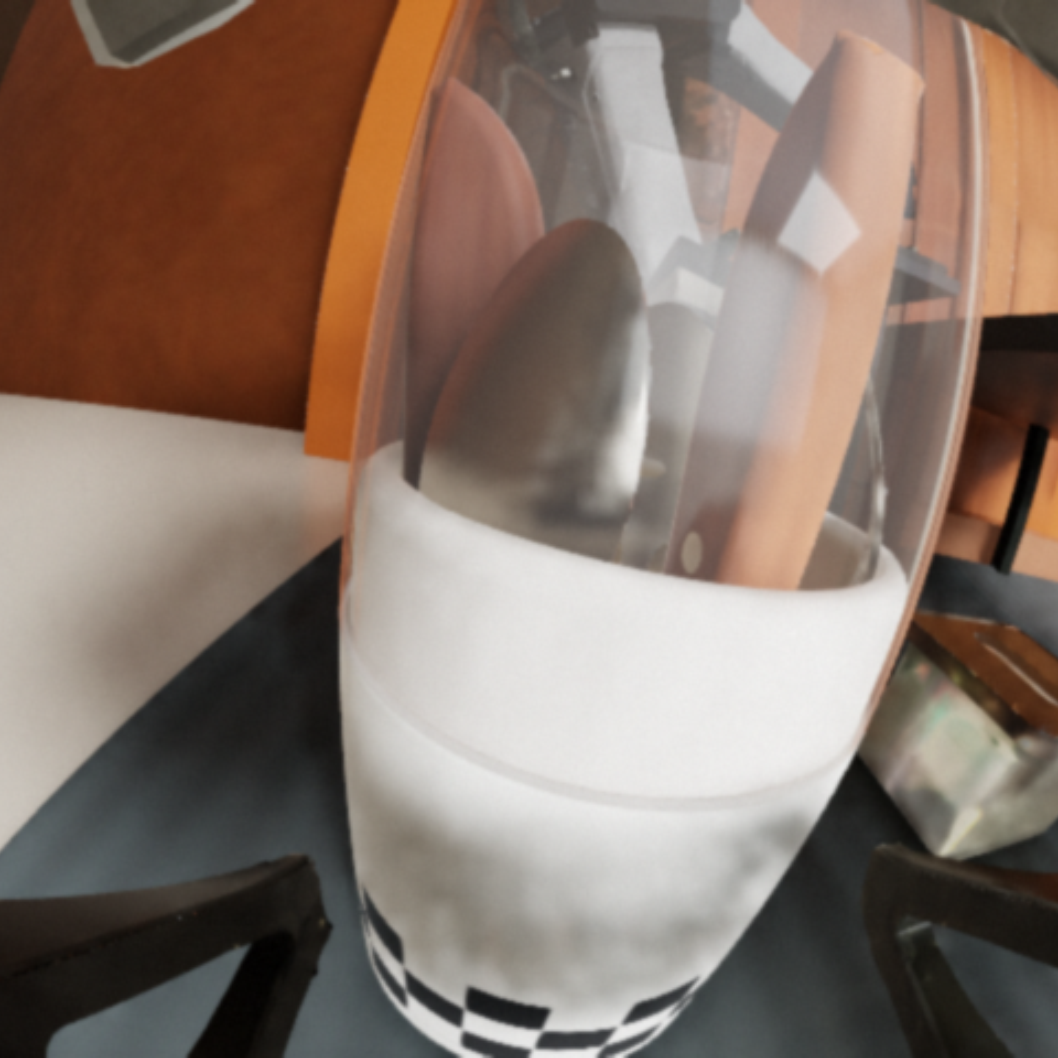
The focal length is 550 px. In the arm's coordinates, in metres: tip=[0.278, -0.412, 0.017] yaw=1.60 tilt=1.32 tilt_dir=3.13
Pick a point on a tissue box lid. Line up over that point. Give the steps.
Tissue box lid: at (1026, 713)
Going straight down, the gripper lands: below the picture
Offset right in the picture ≈ 0.191 m
Offset up in the picture ≈ 0.086 m
Picture right, in the arm's axes = (cos(yaw), sin(yaw)) = (cos(1.60), sin(1.60)) = (-0.029, 1.000)
Picture up, in the arm's axes = (-sin(yaw), cos(yaw)) = (-1.000, -0.029)
Move = offset right · picture right + offset up · picture up = 0.191 · (-0.029, 1.000) + 0.086 · (-1.000, -0.029) = (-0.092, 0.189) m
Target = tip + move = (0.278, -0.412) + (-0.092, 0.189) = (0.186, -0.223) m
Distance to move = √((-0.092)² + 0.189²) = 0.210 m
Lined up already (within 0.02 m)? 0.210 ≥ 0.02, so no
